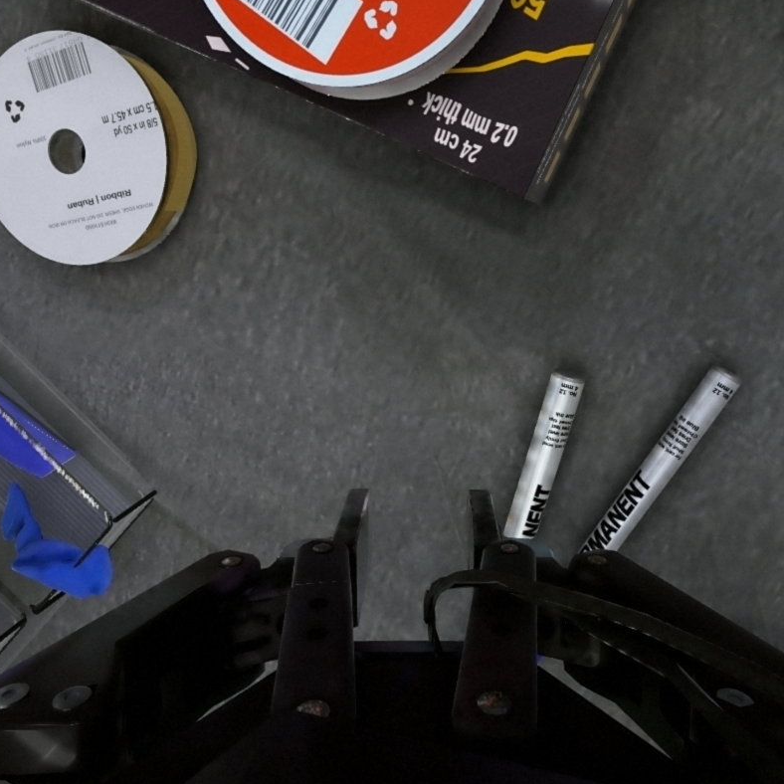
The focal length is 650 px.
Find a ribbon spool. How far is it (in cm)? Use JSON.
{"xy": [118, 114], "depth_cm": 28.2}
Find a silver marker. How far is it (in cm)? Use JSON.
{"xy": [558, 417], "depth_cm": 27.7}
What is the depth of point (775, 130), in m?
0.253
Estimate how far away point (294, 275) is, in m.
0.305
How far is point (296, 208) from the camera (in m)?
0.297
